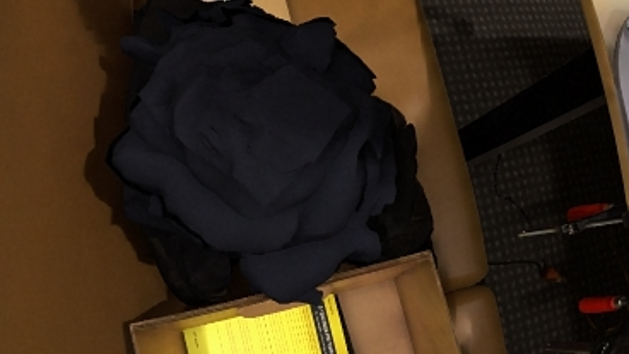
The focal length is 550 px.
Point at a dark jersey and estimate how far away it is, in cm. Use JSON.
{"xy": [288, 168], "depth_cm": 43.3}
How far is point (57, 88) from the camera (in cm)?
50.2
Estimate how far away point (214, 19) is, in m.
0.549
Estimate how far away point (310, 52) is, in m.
0.489
